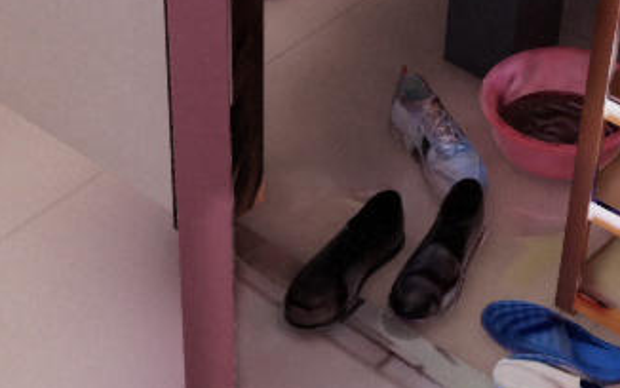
Measured from the camera, the pink door seen at <208, 153> is 6 feet away.
The distance between the lens and the blue white slipper seen at <548, 383> is 9 feet.
The distance from the camera to the black shoe seen at <358, 244> is 10 feet.
The estimated depth of the sneaker seen at <440, 139> from the camera is 10 feet.
The camera sees point <613, 63> at a depth of 9 feet.
